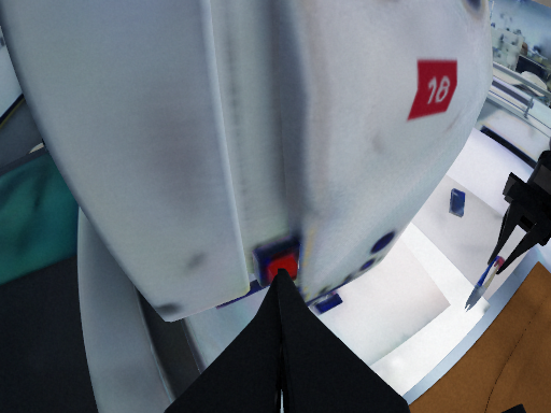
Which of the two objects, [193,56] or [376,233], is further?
[376,233]

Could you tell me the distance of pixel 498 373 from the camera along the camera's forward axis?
201 millimetres

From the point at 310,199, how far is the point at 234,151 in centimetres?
3.1

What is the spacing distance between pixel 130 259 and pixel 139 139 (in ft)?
0.137

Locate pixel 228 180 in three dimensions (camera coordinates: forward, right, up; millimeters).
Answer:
(82, -14, 8)

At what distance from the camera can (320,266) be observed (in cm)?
14.4

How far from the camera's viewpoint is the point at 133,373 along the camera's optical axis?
216 millimetres

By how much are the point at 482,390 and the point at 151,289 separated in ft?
1.026

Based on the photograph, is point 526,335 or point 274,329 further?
point 526,335

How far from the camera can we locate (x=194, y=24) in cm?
4.9

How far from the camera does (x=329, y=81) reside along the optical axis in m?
0.062

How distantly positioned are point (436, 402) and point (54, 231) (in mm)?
542

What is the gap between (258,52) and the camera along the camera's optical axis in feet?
0.204

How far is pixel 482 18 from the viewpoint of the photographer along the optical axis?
0.247 feet

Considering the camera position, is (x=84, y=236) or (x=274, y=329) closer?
(x=274, y=329)

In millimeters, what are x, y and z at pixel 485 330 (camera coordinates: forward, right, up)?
(241, 238, -140)

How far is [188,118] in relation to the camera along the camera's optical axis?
6.3 centimetres
